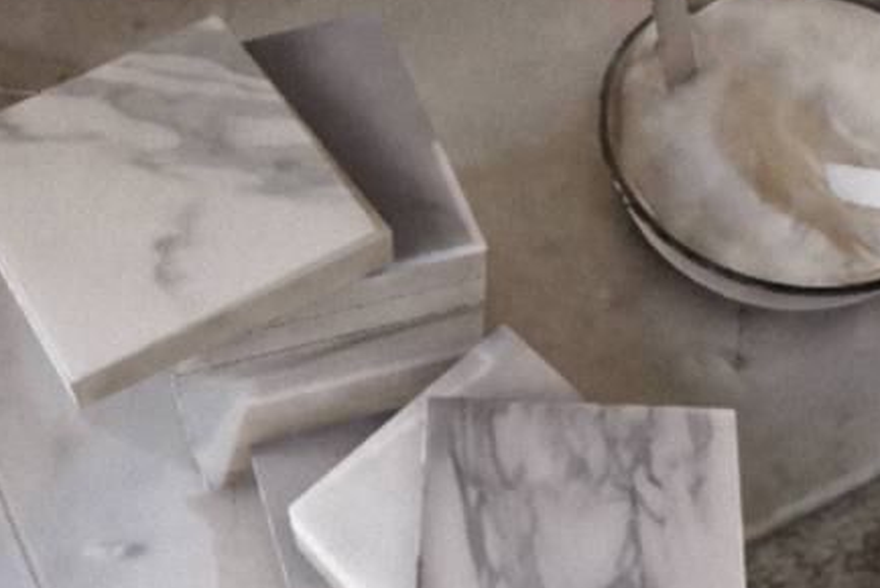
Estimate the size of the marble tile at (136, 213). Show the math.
Physical span ≈ 10.1 cm
Edge pixels: (4, 276), (310, 131)
Span in the image = √((310 - 4)² + (276 - 131)²) = 339 px
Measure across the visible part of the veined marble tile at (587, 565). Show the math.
Physical span ≈ 9.9 cm
Edge pixels: (416, 558), (745, 572)
Span in the image = √((745 - 416)² + (572 - 558)²) = 329 px
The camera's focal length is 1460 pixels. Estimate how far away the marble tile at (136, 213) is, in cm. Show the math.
Depth = focal length · physical span / span in the image = 1460 · 10.1 / 339 = 43.5 cm
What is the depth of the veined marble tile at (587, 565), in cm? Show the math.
Depth = focal length · physical span / span in the image = 1460 · 9.9 / 329 = 43.9 cm
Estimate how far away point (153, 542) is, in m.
0.519
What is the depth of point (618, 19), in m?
0.643
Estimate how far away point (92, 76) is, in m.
0.460
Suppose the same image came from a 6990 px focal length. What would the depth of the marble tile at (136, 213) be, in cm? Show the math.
Depth = focal length · physical span / span in the image = 6990 · 10.1 / 339 = 208.3 cm
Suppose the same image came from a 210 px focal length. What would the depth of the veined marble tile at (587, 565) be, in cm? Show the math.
Depth = focal length · physical span / span in the image = 210 · 9.9 / 329 = 6.3 cm
